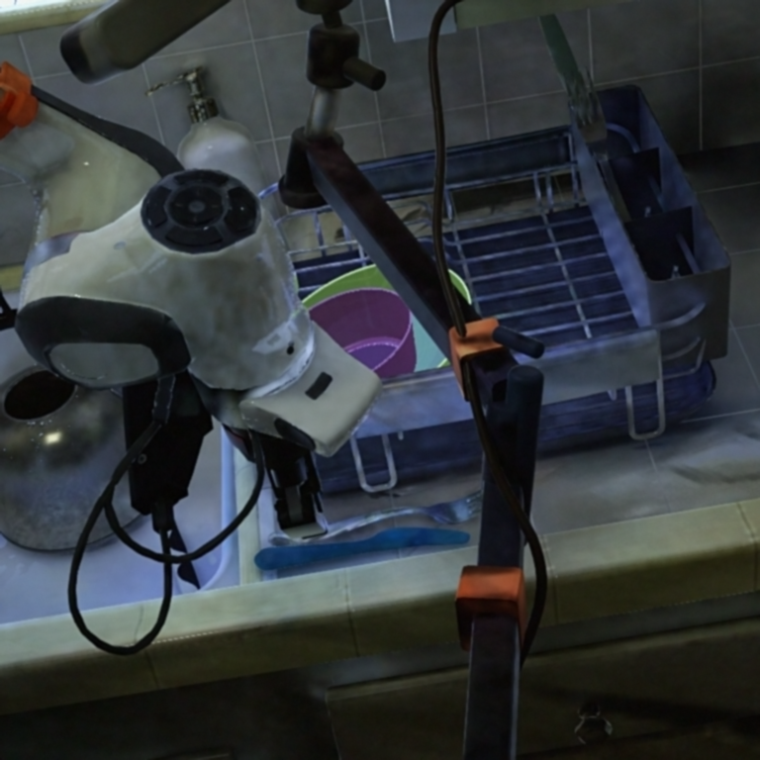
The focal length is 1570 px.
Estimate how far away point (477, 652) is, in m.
0.62
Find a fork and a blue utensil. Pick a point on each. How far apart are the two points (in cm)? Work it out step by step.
Fork: at (593, 134), depth ≈ 136.3 cm
Blue utensil: at (281, 555), depth ≈ 124.9 cm
Offset across the image ≈ 44.2 cm
Depth offset = 136.3 - 124.9 = 11.4 cm
Total distance = √(offset across the image² + depth offset²) = √(44.2² + 11.4²) = 45.6 cm
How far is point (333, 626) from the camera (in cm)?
119.5
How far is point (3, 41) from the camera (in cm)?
147.5
